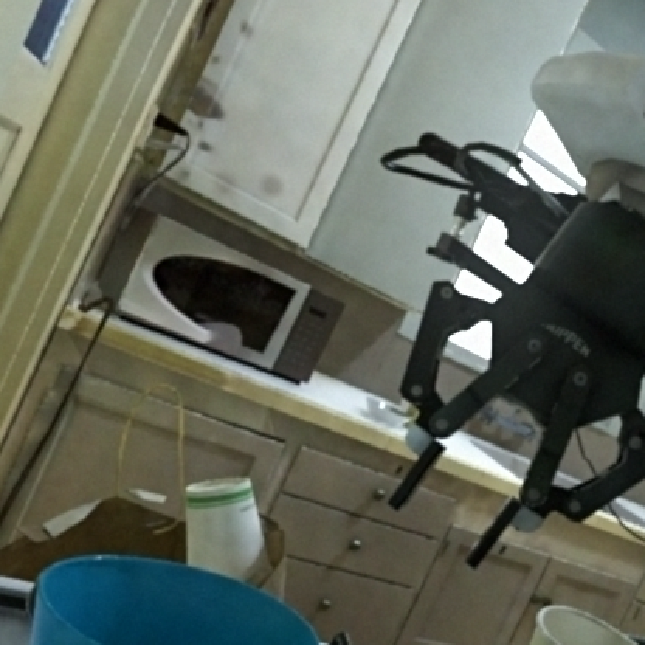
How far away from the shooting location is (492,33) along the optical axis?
190.1 cm

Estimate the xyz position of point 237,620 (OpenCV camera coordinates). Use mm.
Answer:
(-39, 158, 358)

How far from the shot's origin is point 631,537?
1.912 meters

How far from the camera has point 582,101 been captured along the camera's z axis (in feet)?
0.860

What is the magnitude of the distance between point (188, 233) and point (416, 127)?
69.7cm

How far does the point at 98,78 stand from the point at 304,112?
23.81 inches

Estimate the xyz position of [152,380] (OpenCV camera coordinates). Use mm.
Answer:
(-334, 143, 1632)

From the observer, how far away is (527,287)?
30.1cm

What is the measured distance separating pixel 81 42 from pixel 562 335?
1.311 m

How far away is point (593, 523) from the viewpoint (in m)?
1.876

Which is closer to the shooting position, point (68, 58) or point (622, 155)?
point (622, 155)

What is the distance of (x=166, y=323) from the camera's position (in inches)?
66.95

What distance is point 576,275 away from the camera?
10.78 inches

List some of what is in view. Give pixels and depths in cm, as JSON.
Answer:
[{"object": "microwave", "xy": [172, 269], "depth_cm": 167.5}, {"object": "blue bowl", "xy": [107, 602], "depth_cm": 34.7}]

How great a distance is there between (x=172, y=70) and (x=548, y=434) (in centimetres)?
171.2

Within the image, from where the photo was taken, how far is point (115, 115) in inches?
56.10
